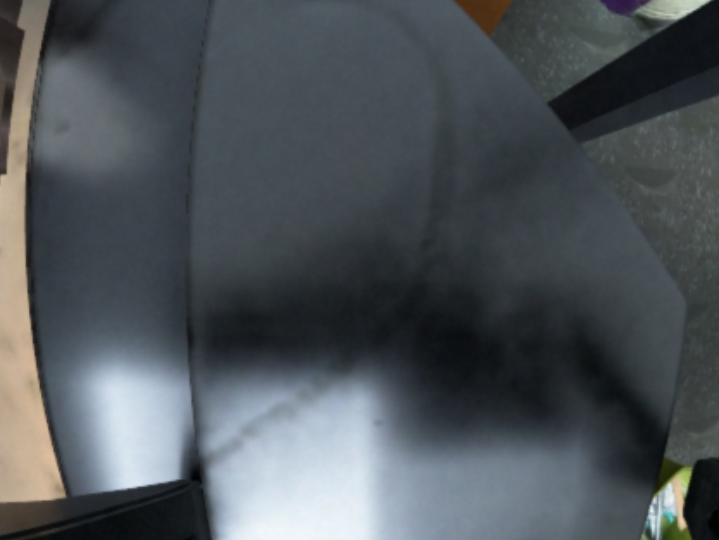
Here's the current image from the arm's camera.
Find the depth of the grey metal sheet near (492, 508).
7.6 cm
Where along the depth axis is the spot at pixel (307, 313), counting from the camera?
7.2 cm
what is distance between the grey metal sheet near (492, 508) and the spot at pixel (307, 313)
5.0 cm
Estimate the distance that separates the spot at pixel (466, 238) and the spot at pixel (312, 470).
4.7 cm
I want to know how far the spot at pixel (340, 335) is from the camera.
7.2 cm
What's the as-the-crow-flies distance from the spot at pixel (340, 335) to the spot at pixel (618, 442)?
5.8 cm
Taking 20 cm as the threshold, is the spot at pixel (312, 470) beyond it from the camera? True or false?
false
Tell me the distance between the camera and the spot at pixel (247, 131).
6.9 cm
